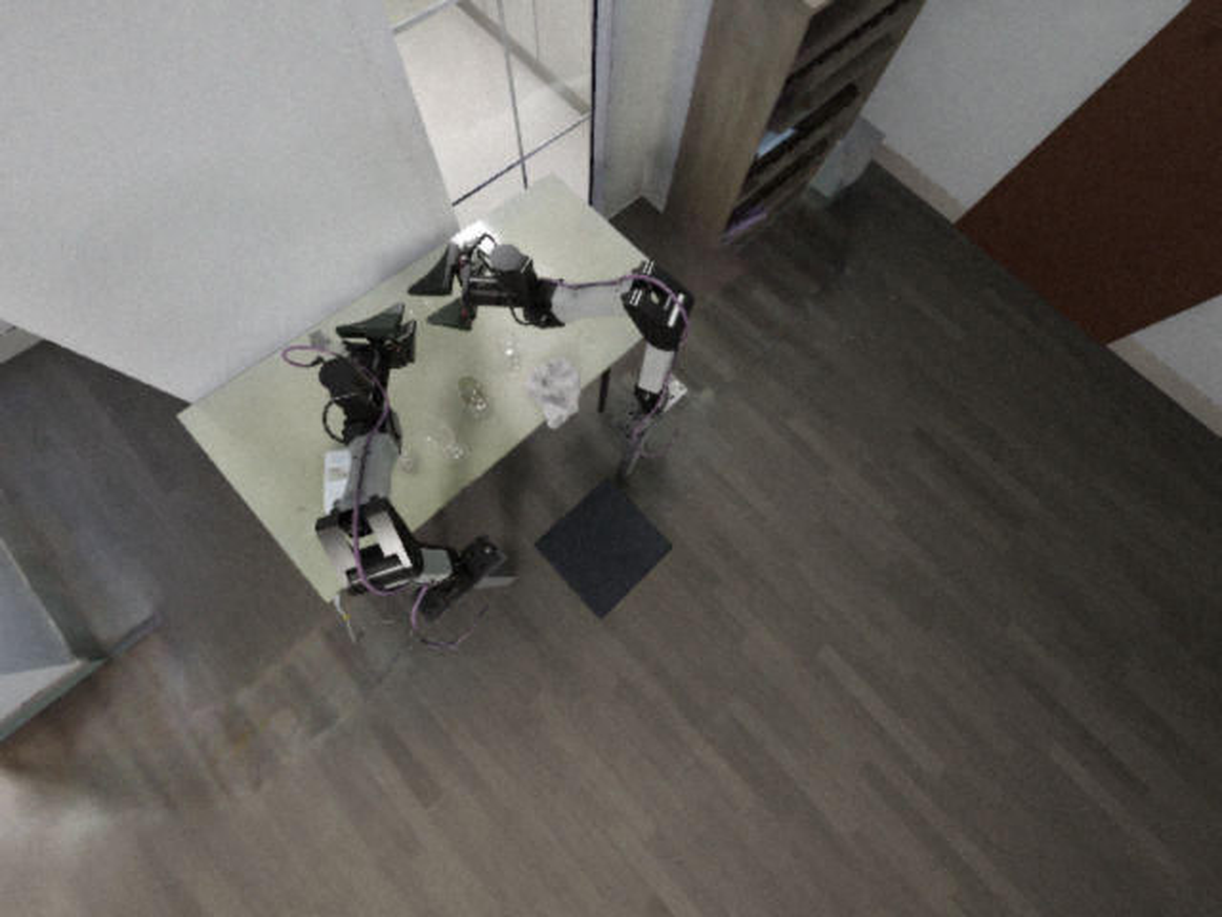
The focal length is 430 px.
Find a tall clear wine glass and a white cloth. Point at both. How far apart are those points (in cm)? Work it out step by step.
Tall clear wine glass: pixel (455, 453), depth ≈ 103.8 cm
White cloth: pixel (550, 384), depth ≈ 106.5 cm
Gap across the image ≈ 28.1 cm
Depth gap = 106.5 - 103.8 = 2.7 cm
Total distance = sqrt(gap across the image^2 + depth gap^2) = sqrt(28.1^2 + 2.7^2) = 28.2 cm
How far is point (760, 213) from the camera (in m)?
2.195
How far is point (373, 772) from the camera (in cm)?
149.6
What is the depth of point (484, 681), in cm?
159.3
